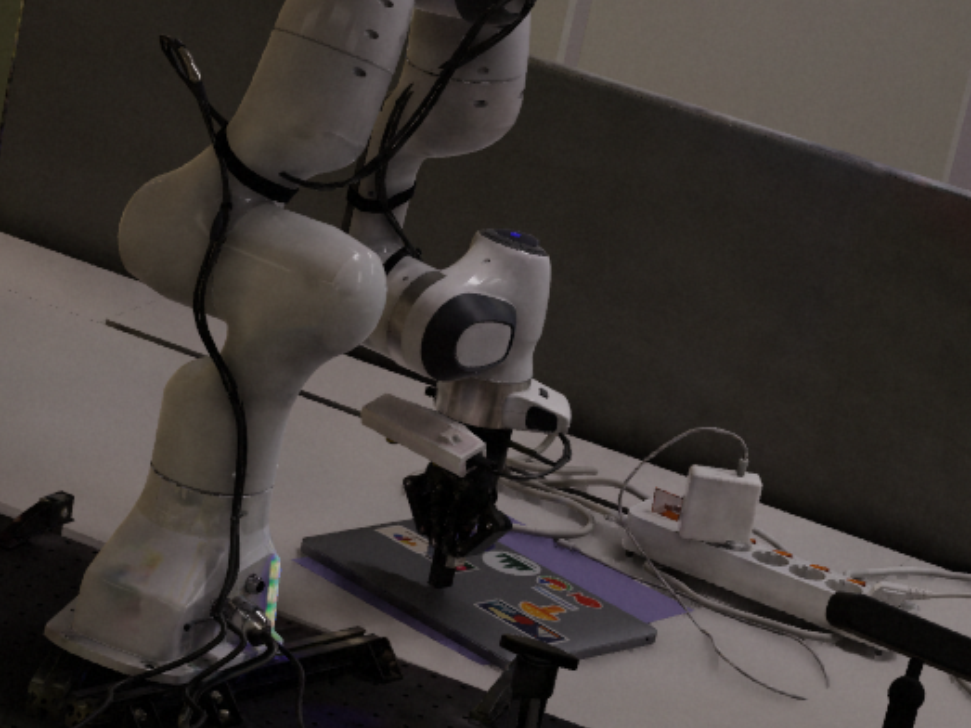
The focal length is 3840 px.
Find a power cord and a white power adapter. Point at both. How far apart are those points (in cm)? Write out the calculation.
Power cord: pixel (730, 610), depth ≈ 386.5 cm
White power adapter: pixel (719, 504), depth ≈ 389.2 cm
Offset in the image plane ≈ 10.6 cm
Depth offset = 389.2 - 386.5 = 2.7 cm
Straight-line distance = √(offset in the image plane² + depth offset²) = √(10.6² + 2.7²) = 10.9 cm
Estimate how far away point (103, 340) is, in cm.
429.5
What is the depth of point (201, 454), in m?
3.294
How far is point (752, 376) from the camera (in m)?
4.177
